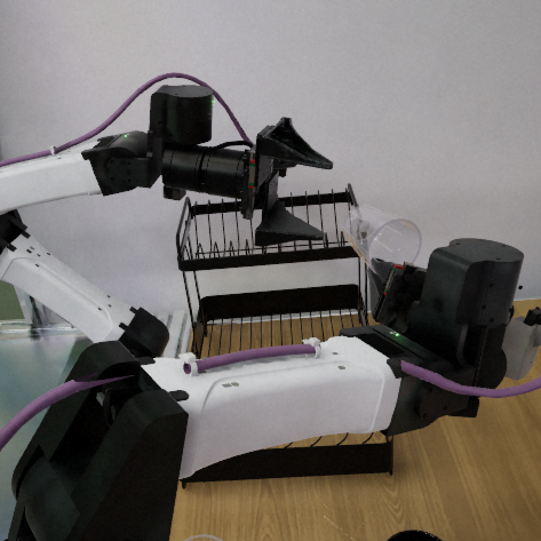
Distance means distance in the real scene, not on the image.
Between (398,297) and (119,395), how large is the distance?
1.067ft

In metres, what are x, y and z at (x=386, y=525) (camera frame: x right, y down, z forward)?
(0.139, 0.308, 0.814)

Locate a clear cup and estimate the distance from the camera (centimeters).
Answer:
(389,229), 74.8 centimeters

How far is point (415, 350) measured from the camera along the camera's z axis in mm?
500

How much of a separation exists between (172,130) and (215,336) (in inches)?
20.39

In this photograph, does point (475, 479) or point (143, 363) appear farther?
point (475, 479)

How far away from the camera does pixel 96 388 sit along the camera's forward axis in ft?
1.344

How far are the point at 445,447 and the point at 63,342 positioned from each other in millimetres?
716

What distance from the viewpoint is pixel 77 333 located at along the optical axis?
1.277 metres

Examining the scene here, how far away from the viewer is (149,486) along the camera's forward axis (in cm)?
35.4

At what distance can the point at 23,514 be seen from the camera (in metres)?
0.390

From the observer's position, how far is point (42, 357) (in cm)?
121.3

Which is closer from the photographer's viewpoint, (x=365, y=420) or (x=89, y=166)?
(x=365, y=420)

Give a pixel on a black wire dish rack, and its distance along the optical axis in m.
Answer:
(271, 299), 1.205 m

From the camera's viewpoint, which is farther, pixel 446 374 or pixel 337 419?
pixel 446 374

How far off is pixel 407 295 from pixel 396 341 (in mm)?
128

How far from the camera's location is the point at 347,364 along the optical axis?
1.508ft

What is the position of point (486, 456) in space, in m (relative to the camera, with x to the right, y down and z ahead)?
(0.285, 0.247, 0.899)

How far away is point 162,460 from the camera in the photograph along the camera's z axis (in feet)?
1.159
